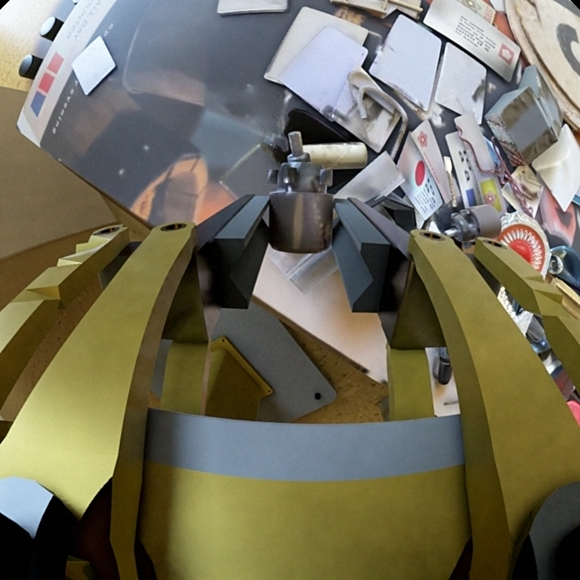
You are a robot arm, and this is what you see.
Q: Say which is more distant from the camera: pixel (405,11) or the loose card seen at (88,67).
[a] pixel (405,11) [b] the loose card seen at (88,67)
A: [b]
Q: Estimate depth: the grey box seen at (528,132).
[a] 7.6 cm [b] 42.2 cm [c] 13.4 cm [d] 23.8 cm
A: [c]
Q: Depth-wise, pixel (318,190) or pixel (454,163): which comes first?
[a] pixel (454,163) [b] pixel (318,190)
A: [b]
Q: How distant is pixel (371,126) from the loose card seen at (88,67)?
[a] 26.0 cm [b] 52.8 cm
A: [a]
